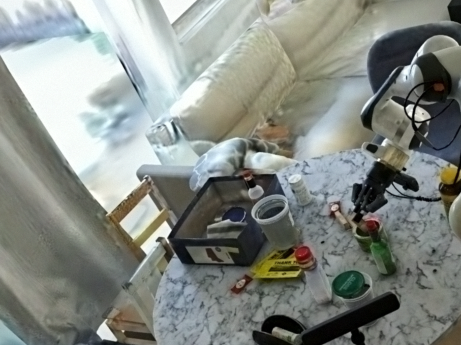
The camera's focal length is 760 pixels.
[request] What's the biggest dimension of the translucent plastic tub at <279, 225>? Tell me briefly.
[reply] My estimate is 17 cm.
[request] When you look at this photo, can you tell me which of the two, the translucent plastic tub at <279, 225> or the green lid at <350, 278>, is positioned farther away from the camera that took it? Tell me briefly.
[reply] That would be the translucent plastic tub.
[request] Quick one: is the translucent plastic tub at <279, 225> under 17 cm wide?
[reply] yes
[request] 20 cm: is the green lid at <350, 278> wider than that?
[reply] no
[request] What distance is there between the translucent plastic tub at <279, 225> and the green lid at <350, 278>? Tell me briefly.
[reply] Straight line: 38 cm.
